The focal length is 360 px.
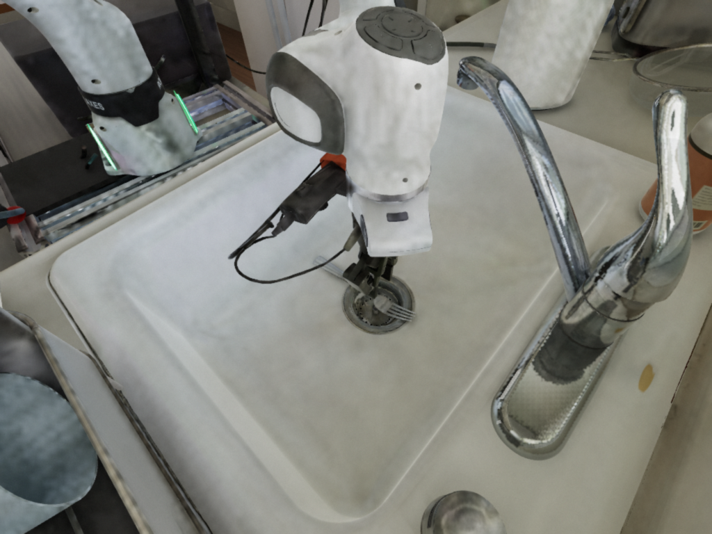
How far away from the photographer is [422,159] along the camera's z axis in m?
0.330

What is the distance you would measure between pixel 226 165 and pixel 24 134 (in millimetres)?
689

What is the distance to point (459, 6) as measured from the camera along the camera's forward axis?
3.830 feet

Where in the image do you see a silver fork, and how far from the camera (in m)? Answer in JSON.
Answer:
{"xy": [380, 300], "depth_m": 0.600}

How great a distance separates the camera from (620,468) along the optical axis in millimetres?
264

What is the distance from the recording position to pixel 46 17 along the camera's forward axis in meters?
0.454

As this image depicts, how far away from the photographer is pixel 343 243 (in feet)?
2.185

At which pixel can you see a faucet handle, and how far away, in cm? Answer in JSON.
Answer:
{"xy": [624, 269], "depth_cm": 24.4}

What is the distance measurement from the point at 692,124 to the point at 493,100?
445mm

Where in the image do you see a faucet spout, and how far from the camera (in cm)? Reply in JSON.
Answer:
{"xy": [507, 92], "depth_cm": 31.9}

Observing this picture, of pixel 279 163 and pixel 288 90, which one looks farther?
pixel 279 163

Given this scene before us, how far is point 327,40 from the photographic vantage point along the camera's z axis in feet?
0.975

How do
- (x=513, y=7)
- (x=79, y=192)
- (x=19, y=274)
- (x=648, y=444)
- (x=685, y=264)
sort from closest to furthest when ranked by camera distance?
(x=685, y=264)
(x=648, y=444)
(x=19, y=274)
(x=513, y=7)
(x=79, y=192)

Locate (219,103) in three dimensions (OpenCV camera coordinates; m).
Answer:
(-0.322, -0.386, 0.848)

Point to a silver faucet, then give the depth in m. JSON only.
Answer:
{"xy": [535, 402], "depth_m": 0.283}

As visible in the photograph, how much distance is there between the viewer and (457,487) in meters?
0.261

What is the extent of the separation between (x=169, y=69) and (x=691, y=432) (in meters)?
1.059

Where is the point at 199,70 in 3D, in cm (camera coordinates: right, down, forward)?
(-36.8, -46.3, 84.7)

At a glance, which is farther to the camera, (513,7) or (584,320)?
(513,7)

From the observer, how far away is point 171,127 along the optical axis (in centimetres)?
63.3

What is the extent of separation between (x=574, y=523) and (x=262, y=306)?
0.469m
